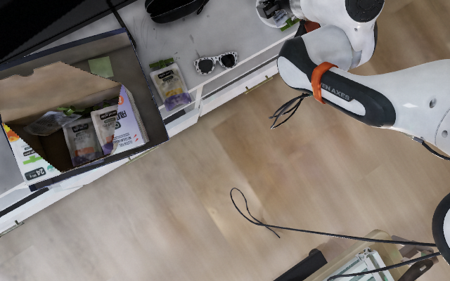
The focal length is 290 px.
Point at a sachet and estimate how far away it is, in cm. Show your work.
Position in the image: (176, 85)
Endpoints: (159, 60), (179, 106)
Size in pixels = sqrt((179 - 159)**2 + (106 - 60)**2) = 50 px
Real size ~ 12.9 cm
Distance = focal length * real size / size in pixels = 290 * 12.9 / 50 = 74.8 cm
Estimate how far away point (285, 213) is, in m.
1.396
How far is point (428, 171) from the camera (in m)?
1.510
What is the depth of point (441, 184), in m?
1.514
